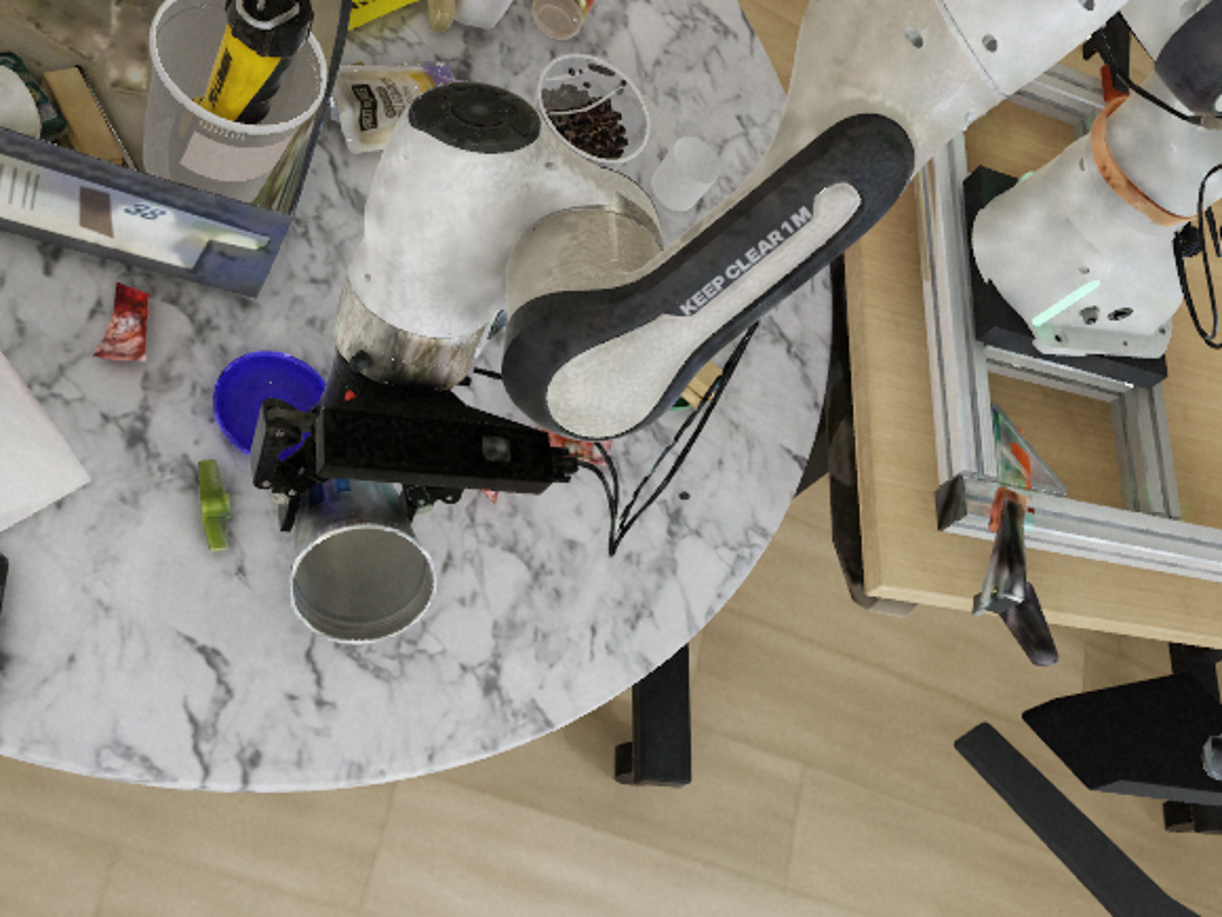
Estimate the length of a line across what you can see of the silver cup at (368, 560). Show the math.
True span ≈ 9.2 cm
Endpoints: (292, 560), (431, 560)
Span in pixels = 431 − 292 = 139 px
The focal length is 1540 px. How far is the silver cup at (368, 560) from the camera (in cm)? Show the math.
Distance from the camera = focal length × true span / span in pixels = 1540 × 9.2 / 139 = 101.9 cm
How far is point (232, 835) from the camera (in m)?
1.742
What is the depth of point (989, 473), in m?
1.332
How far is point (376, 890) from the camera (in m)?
1.800
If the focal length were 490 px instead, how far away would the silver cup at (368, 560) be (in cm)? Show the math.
Distance from the camera = focal length × true span / span in pixels = 490 × 9.2 / 139 = 32.4 cm
